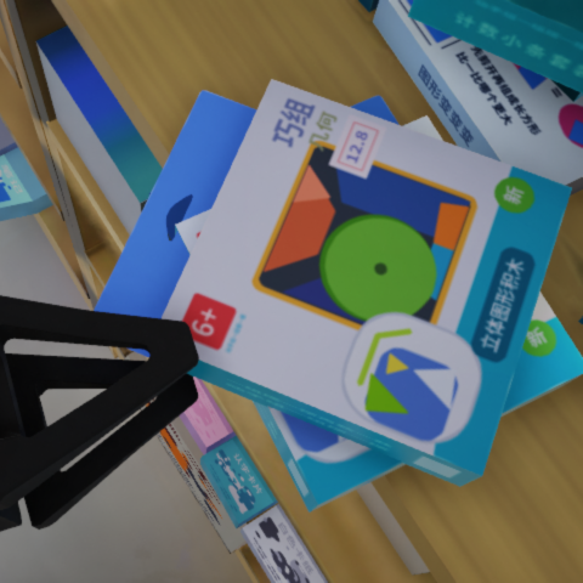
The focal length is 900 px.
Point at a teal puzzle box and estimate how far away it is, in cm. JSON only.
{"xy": [361, 279], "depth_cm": 31.9}
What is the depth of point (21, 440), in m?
0.264
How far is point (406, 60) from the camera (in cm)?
40.3
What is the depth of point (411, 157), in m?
0.335
